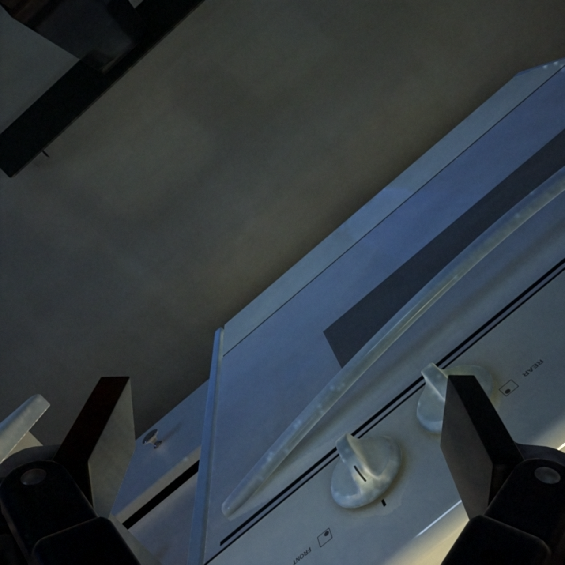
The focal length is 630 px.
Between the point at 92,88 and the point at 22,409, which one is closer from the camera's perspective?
the point at 22,409

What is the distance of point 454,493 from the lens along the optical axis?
356 mm

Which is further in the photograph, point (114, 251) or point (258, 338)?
point (114, 251)

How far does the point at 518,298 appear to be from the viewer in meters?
0.473

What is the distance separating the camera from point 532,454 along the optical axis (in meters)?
0.129

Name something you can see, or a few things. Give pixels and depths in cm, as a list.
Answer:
- stove knob (379, 467): 39.6 cm

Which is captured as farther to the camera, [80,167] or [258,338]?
[80,167]

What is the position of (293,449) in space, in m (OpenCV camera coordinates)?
(0.010, 0.142, 0.539)

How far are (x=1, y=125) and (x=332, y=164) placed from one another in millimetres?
633

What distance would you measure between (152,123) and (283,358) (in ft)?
2.102

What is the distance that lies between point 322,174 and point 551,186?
77.6 centimetres

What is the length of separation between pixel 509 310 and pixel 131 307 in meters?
0.927

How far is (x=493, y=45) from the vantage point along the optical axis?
1.223 metres

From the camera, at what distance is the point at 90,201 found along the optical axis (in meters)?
1.228

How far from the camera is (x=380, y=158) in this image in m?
1.247

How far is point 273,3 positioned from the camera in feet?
3.895

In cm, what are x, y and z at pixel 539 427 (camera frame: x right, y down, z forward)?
(14.2, 8.0, 35.1)

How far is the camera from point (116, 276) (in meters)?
1.256
